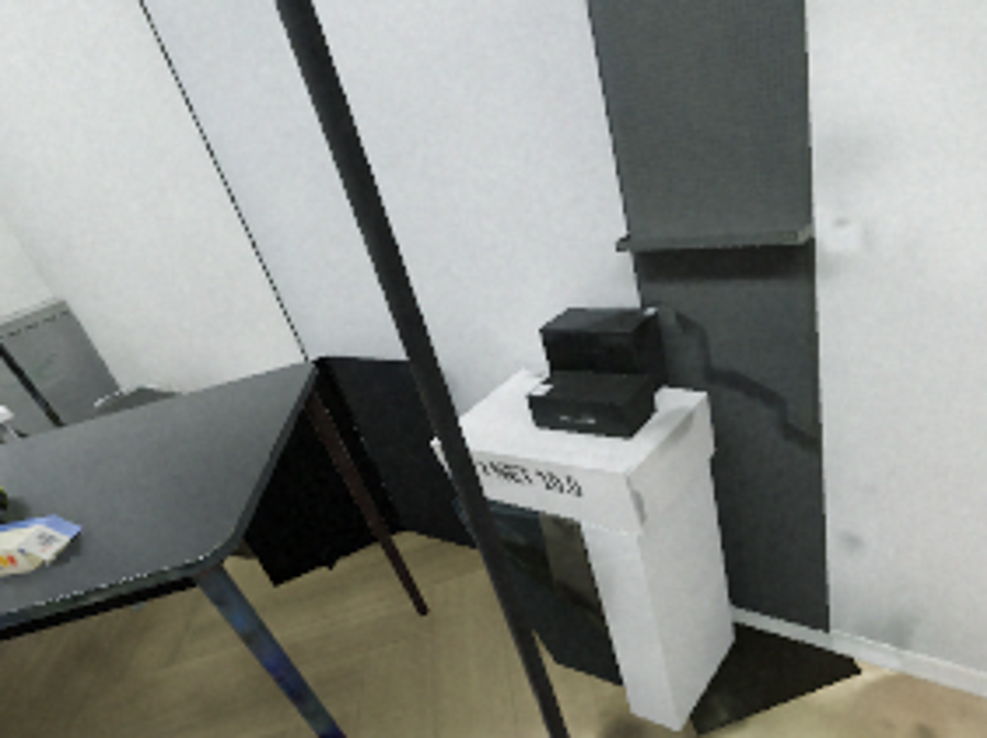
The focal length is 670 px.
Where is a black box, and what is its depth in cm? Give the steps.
Pixel: (582, 337)
Opposite edges: (543, 351), (664, 351)
Span in pixels = 664 - 543 = 121 px
True span ≈ 22.3 cm
Depth = focal length · true span / span in pixels = 670 · 22.3 / 121 = 123.5 cm
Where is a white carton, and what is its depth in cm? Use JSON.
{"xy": [663, 463], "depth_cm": 109.6}
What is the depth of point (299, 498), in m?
2.00
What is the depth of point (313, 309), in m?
1.82
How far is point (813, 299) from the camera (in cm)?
102.9
